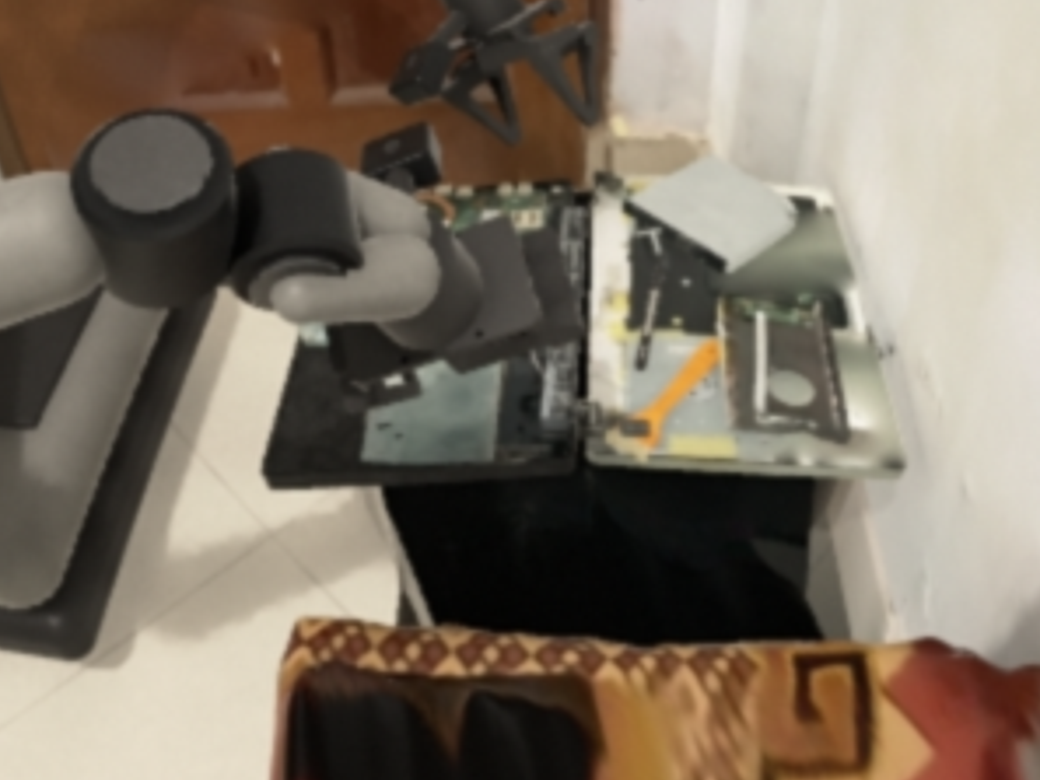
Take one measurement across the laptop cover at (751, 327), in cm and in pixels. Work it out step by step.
True size ≈ 23.8 cm
Endpoints: (592, 317), (874, 335)
Apparent size = √((874 - 592)² + (335 - 317)²) = 283 px
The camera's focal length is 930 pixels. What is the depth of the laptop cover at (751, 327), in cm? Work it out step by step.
Depth = focal length × true size / apparent size = 930 × 23.8 / 283 = 78.2 cm
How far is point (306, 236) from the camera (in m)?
0.357
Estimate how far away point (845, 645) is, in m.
0.417
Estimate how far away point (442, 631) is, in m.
0.441
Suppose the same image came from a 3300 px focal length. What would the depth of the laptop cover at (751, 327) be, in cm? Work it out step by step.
Depth = focal length × true size / apparent size = 3300 × 23.8 / 283 = 277.5 cm
